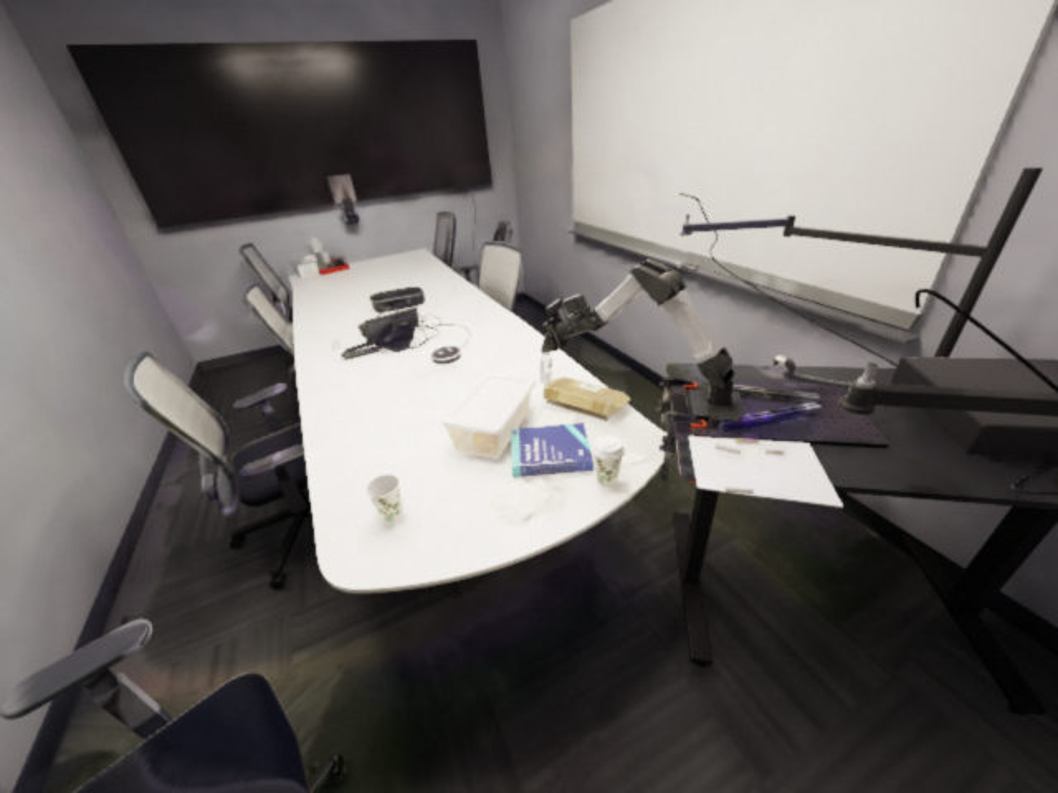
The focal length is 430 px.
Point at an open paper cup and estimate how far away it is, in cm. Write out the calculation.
Location: (382, 484)
Edges: (381, 475), (387, 523)
Span in pixels = sqrt((387 - 381)**2 + (523 - 475)**2) = 48 px
Real span ~ 12.7 cm
Depth = focal length * real span / span in pixels = 430 * 12.7 / 48 = 113.8 cm
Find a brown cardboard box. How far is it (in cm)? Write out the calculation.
Location: (574, 397)
Edges: (544, 388), (620, 407)
Span in pixels = sqrt((620 - 544)**2 + (407 - 388)**2) = 78 px
Real span ~ 29.2 cm
Depth = focal length * real span / span in pixels = 430 * 29.2 / 78 = 161.0 cm
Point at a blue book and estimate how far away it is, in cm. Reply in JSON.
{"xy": [548, 453], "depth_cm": 129.4}
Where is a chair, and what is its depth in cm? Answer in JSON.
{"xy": [276, 456], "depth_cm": 162.0}
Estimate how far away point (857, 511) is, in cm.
191.1
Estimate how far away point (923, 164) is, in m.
1.36
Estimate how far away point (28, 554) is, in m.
1.52
